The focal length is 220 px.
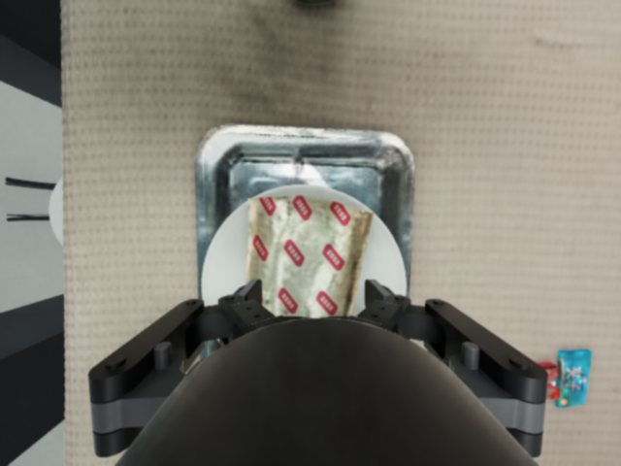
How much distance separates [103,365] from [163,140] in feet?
0.677

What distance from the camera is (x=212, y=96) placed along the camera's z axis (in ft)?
0.675

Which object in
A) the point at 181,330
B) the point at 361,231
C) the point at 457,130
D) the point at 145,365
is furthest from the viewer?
the point at 457,130

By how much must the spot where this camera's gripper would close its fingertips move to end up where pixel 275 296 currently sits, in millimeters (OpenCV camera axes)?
(-31, 7, 7)

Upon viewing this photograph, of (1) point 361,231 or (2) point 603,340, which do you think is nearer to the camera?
(1) point 361,231

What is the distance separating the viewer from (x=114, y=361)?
2.62 inches

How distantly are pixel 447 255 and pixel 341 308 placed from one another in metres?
0.121

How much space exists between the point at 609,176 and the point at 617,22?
0.140 meters

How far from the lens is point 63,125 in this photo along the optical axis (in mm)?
208

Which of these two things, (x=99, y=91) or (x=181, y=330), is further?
(x=99, y=91)

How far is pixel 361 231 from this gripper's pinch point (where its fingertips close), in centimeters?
6.4

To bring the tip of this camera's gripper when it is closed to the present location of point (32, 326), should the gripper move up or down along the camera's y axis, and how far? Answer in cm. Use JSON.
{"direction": "down", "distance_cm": 9.4}

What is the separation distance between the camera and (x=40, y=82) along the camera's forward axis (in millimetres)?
322

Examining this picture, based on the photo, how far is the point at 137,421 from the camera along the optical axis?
6.4 centimetres

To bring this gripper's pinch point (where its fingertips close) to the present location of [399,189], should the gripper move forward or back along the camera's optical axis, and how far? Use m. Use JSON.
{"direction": "forward", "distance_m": 0.026}

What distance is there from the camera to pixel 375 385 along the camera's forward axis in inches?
1.05

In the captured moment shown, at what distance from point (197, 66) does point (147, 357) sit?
0.796 feet

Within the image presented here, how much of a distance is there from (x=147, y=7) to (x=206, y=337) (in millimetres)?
292

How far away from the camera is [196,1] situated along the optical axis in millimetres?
201

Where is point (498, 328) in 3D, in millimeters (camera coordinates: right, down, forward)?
(189, 96, 220)

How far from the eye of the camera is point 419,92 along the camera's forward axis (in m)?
0.206

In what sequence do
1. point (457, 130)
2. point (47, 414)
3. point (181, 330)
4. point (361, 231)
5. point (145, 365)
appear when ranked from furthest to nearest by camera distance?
point (47, 414) > point (457, 130) > point (361, 231) > point (181, 330) > point (145, 365)

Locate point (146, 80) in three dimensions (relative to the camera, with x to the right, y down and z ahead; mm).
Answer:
(-155, -144, 205)

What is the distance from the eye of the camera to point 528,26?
20.2 centimetres

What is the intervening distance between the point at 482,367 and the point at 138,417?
11.0cm

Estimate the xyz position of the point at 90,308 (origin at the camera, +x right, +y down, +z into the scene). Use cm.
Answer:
(-22.0, 7.5, 21.9)

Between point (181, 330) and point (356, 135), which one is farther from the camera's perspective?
point (356, 135)
